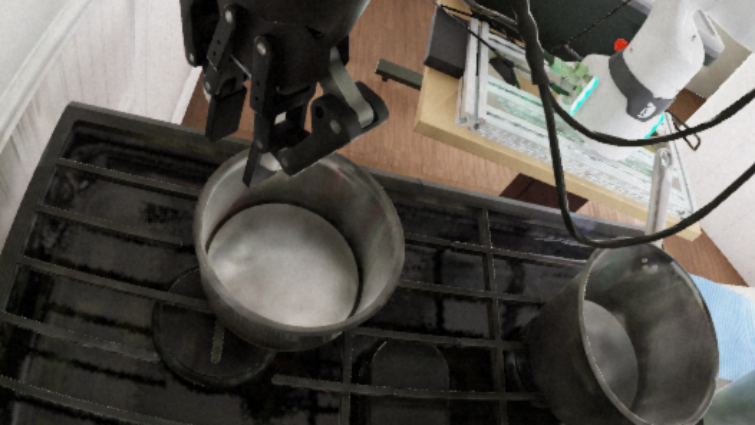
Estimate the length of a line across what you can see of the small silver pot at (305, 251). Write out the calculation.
True span: about 15.1 cm
Opposite edges: (195, 246), (404, 256)
Span in the image = sqrt((404 - 195)^2 + (256 - 246)^2) = 209 px
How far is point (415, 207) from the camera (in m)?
0.548
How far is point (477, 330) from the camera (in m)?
0.511
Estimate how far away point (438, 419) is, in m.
0.406
